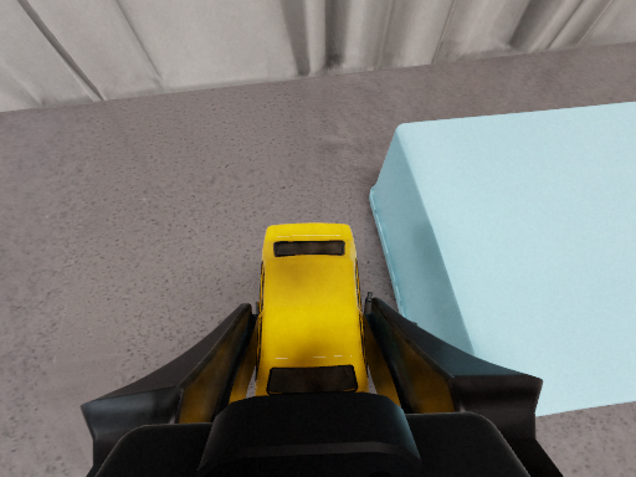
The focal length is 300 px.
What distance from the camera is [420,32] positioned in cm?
43.5

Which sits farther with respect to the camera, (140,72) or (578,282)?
(140,72)

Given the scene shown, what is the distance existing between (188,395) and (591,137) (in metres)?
0.34

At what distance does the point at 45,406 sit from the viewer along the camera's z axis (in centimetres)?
25.0

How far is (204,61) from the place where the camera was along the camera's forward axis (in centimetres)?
40.9

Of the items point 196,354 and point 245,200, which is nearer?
point 196,354

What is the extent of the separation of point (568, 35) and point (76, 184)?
749mm

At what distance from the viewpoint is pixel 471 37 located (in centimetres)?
51.2

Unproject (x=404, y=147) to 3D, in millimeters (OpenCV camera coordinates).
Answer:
(70, -74, 245)

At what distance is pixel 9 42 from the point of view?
1.255 ft

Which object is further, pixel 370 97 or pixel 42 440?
pixel 370 97

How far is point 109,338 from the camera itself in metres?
0.28

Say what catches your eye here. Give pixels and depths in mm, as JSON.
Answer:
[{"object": "yellow toy car", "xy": [319, 261], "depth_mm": 121}]

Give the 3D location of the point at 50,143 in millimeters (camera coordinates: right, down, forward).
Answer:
(-341, -121, 382)

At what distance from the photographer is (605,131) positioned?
255 mm

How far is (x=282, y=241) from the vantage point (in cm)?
13.6

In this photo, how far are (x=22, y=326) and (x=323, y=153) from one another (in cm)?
35.3

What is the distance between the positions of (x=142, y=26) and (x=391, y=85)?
329 millimetres
